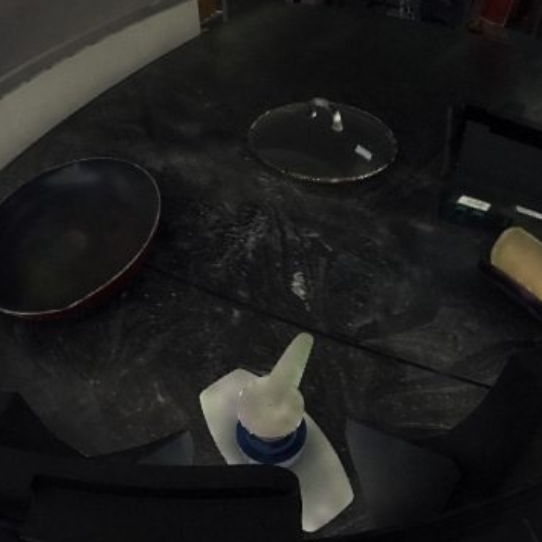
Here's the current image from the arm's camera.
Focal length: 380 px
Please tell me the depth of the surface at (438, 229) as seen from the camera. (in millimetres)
The distance between the camera and the surface at (438, 229) comes out to 457 mm.
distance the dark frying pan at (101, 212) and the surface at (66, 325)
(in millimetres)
The real-world distance between the dark frying pan at (101, 212) and the surface at (66, 325) is approximately 177 mm.
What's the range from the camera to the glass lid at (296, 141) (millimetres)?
The glass lid at (296, 141) lies at roughly 532 mm from the camera.
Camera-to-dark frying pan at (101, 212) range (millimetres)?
The depth of the dark frying pan at (101, 212) is 483 mm.
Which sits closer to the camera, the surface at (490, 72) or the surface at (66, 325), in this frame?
Of the two, the surface at (490, 72) and the surface at (66, 325), the one nearest the camera is the surface at (66, 325).
